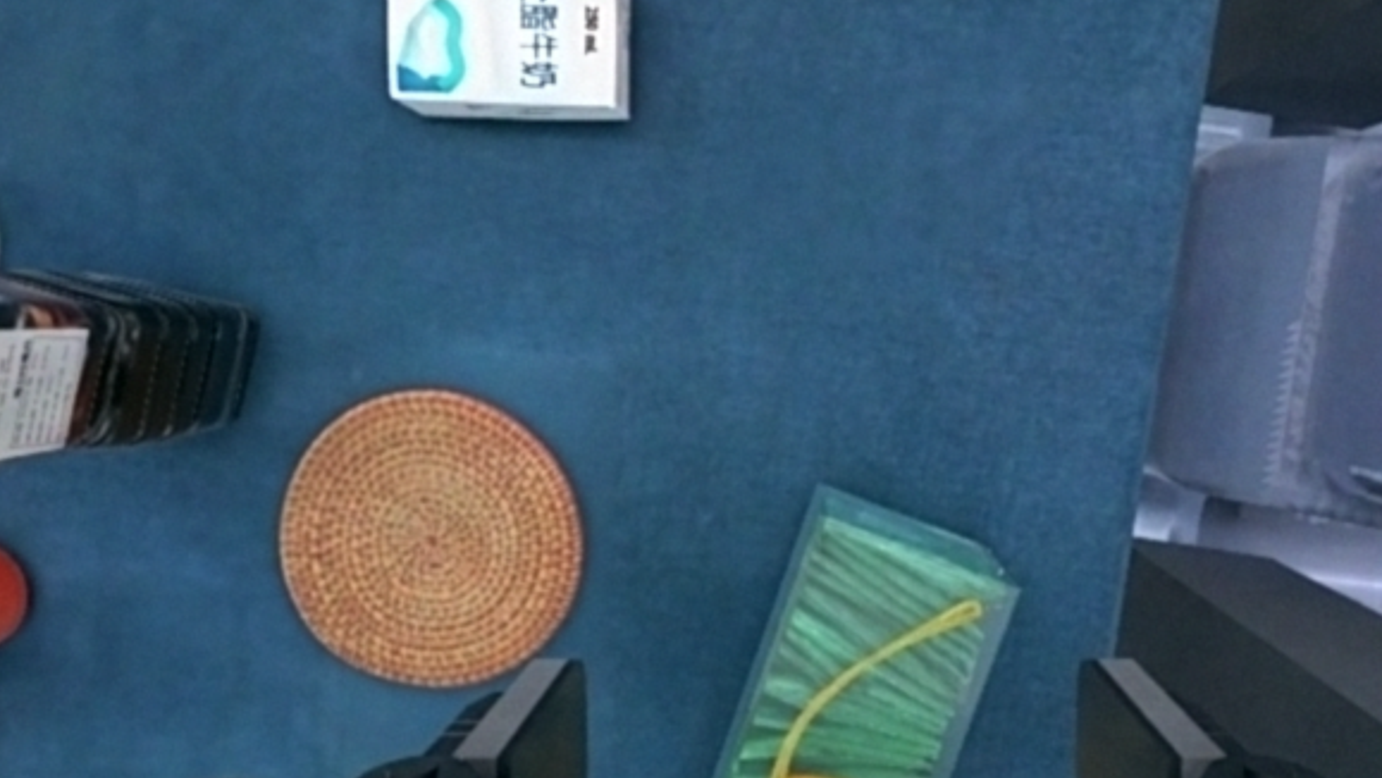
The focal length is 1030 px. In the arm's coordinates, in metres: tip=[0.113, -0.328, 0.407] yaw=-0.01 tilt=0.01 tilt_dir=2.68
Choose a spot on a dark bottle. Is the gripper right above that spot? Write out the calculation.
Dark bottle: pixel (139, 359)
Where the gripper would land: (819, 437)
Gap right in the image ≈ -0.289 m
Gap up in the image ≈ 0.044 m
Image right, in the arm's axes = (cos(yaw), sin(yaw)) = (cos(-0.01), sin(-0.01)) = (1.000, -0.010)
Image up, in the arm's axes = (-sin(yaw), cos(yaw)) = (0.010, 1.000)
Move = gap right × image right + gap up × image up = -0.289 × (1.000, -0.010) + 0.044 × (0.010, 1.000) = (-0.289, 0.047) m
New position = tip + move = (0.113, -0.328) + (-0.289, 0.047) = (-0.176, -0.281) m
Length of the move = √((-0.289)² + 0.047²) = 0.293 m
Lined up (within 0.02 m)? 0.293 ≥ 0.02, so no
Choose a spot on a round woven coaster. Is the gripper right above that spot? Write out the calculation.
Round woven coaster: pixel (426, 497)
Where the gripper would land: (819, 437)
Gap right in the image ≈ -0.204 m
Gap up in the image ≈ -0.030 m
Image right, in the arm's axes = (cos(yaw), sin(yaw)) = (cos(-0.01), sin(-0.01)) = (1.000, -0.010)
Image up, in the arm's axes = (-sin(yaw), cos(yaw)) = (0.010, 1.000)
Move = gap right × image right + gap up × image up = -0.204 × (1.000, -0.010) + (-0.030) × (0.010, 1.000) = (-0.204, -0.028) m
New position = tip + move = (0.113, -0.328) + (-0.204, -0.028) = (-0.091, -0.356) m
Length of the move = √((-0.204)² + (-0.028)²) = 0.206 m
Lined up (within 0.02 m)? 0.206 ≥ 0.02, so no
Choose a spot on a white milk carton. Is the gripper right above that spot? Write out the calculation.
White milk carton: pixel (457, 65)
Where the gripper would land: (819, 437)
Gap right in the image ≈ -0.168 m
Gap up in the image ≈ 0.177 m
Image right, in the arm's axes = (cos(yaw), sin(yaw)) = (cos(-0.01), sin(-0.01)) = (1.000, -0.010)
Image up, in the arm's axes = (-sin(yaw), cos(yaw)) = (0.010, 1.000)
Move = gap right × image right + gap up × image up = -0.168 × (1.000, -0.010) + 0.177 × (0.010, 1.000) = (-0.166, 0.179) m
New position = tip + move = (0.113, -0.328) + (-0.166, 0.179) = (-0.053, -0.149) m
Length of the move = √((-0.166)² + 0.179²) = 0.244 m
Lined up (within 0.02 m)? 0.244 ≥ 0.02, so no
